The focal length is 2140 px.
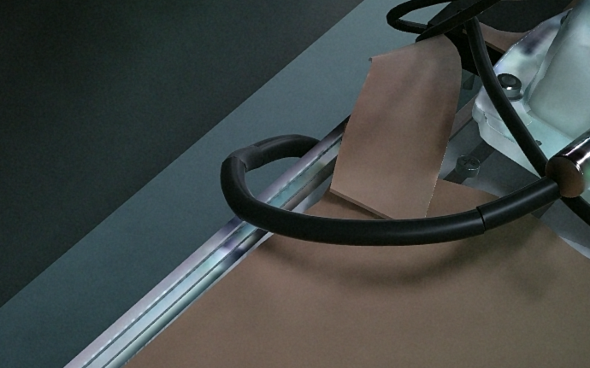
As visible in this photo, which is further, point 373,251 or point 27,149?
point 27,149

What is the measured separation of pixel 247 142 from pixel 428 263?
4.286 ft

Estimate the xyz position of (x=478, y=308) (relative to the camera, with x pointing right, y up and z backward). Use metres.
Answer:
(0.078, -0.053, -0.914)

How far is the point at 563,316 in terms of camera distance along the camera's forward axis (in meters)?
0.919

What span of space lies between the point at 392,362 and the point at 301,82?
146.8cm

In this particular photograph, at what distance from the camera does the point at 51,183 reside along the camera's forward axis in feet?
6.396

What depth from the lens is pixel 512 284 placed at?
36.58 inches

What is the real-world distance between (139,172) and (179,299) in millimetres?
1227

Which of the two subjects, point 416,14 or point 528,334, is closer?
point 528,334

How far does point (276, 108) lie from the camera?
90.08 inches

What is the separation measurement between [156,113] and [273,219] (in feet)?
3.922

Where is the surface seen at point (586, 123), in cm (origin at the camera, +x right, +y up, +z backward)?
(13.0, 2.7, -95.6)

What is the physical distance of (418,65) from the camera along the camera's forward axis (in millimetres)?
1006

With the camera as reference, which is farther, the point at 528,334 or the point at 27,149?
the point at 27,149

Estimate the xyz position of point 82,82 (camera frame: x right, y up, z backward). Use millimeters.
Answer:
(-190, 91, -1914)

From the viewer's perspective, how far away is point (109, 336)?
0.872m

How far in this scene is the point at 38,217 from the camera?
1.956 meters

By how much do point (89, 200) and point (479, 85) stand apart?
0.543m

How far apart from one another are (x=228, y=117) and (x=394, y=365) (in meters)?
1.396

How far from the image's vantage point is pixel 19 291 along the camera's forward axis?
1.991m

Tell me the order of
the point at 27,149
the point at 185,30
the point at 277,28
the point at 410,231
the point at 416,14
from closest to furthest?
the point at 410,231
the point at 27,149
the point at 185,30
the point at 277,28
the point at 416,14

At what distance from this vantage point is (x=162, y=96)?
82.22 inches

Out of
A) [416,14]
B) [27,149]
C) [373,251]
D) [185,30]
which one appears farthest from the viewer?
[416,14]
